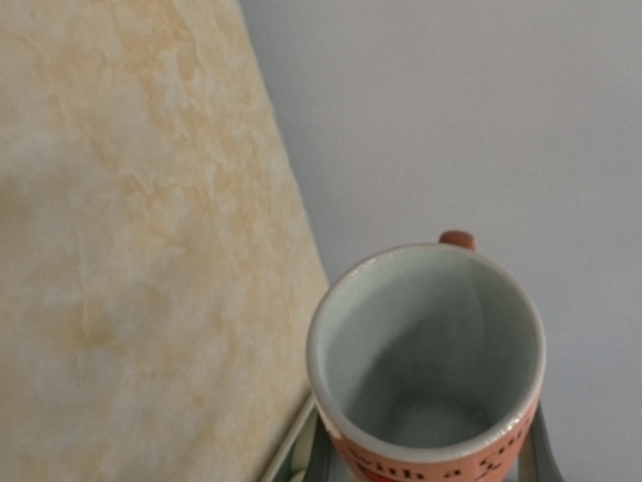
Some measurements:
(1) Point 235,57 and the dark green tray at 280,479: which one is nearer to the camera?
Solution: Point 235,57 is the nearer one.
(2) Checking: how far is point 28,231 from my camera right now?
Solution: Close to 364 mm.
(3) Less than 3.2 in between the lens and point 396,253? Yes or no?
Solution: No
